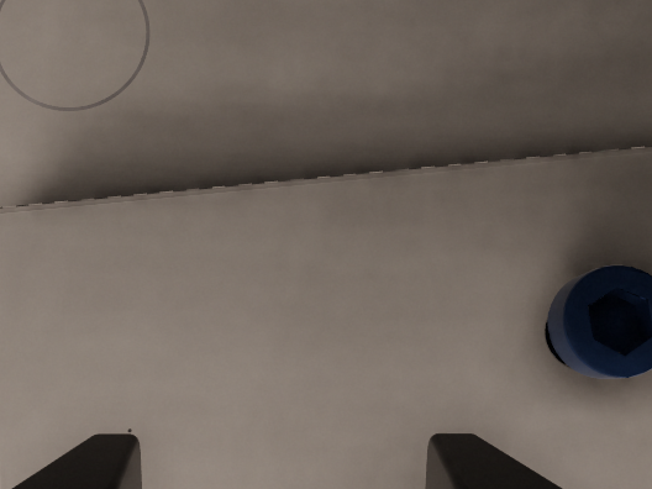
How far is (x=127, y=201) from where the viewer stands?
140 millimetres

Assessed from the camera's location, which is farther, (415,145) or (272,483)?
(415,145)

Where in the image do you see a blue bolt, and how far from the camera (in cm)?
(588, 338), 12.5 cm

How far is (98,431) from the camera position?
0.445 ft

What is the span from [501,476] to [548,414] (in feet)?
0.173

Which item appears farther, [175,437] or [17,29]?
[17,29]

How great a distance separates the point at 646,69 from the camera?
6.32 inches

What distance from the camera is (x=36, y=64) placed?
0.514ft

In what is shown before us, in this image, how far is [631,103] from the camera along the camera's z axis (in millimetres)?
160

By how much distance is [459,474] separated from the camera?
88 millimetres

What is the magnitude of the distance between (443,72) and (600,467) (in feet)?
0.193

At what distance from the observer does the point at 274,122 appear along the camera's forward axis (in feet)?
0.515

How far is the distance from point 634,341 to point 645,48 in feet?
0.167

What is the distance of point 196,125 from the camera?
156mm

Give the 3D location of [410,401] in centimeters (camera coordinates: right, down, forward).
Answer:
(1.0, 2.0, 13.8)

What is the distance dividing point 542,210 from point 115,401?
59 mm

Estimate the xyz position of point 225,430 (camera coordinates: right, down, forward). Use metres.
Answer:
(-0.012, 0.023, 0.136)

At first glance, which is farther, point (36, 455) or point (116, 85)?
point (116, 85)
